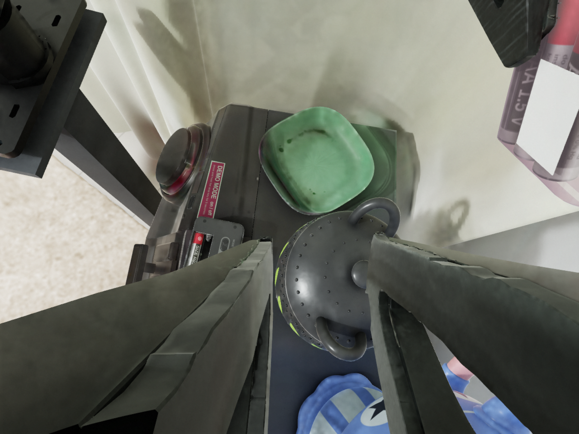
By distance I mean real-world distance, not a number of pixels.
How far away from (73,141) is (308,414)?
45.1 cm

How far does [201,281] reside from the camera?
0.035 meters

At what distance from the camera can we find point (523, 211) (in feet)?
0.924

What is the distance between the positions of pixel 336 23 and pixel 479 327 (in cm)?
42.9

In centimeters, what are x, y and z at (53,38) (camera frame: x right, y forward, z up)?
(-24.4, 34.9, 18.5)

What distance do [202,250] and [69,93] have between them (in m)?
0.225

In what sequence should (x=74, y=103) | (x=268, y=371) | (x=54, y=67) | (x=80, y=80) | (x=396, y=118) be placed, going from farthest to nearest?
(x=396, y=118), (x=74, y=103), (x=80, y=80), (x=54, y=67), (x=268, y=371)

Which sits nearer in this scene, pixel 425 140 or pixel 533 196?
pixel 533 196

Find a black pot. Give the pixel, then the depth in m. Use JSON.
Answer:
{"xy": [288, 311], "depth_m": 0.294}

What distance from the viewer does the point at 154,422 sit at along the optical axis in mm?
20

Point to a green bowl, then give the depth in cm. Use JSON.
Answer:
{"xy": [308, 167], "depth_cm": 44.6}

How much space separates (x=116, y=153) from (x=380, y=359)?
595mm

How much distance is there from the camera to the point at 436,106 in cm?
45.6

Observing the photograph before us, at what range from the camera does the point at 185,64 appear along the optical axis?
48.2cm

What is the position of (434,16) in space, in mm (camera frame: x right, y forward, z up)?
(160, 372, 222)

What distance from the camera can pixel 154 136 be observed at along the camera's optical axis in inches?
51.82

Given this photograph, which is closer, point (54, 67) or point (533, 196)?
point (533, 196)

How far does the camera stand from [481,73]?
1.233 feet

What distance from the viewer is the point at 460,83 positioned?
408 mm
